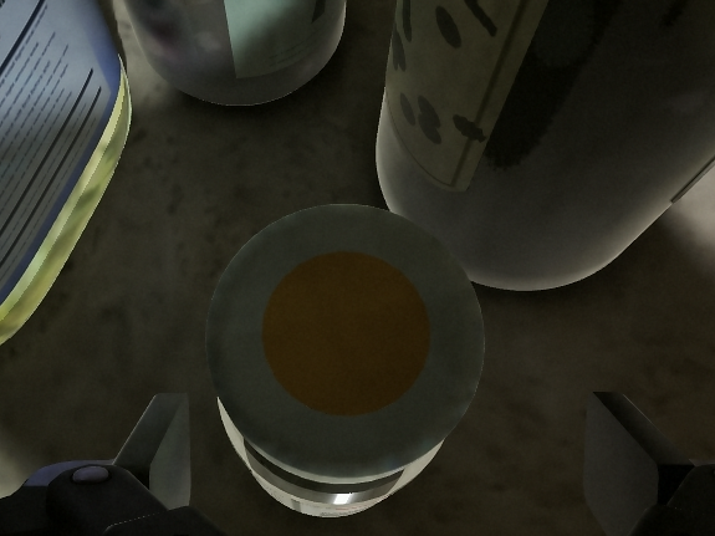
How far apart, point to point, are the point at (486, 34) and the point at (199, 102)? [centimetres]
14.0 cm

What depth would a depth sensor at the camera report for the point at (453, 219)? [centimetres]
22.2 cm

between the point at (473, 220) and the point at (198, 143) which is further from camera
The point at (198, 143)

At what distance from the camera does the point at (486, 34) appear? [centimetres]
15.1 cm

